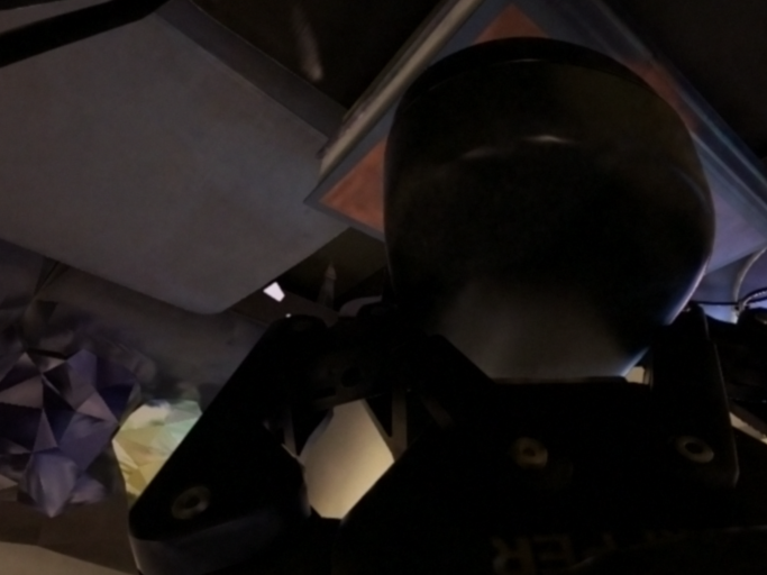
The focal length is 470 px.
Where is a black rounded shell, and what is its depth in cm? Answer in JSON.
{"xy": [594, 213], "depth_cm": 8.3}
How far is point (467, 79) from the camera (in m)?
0.083
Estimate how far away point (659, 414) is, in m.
0.078
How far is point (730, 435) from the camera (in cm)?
7.4
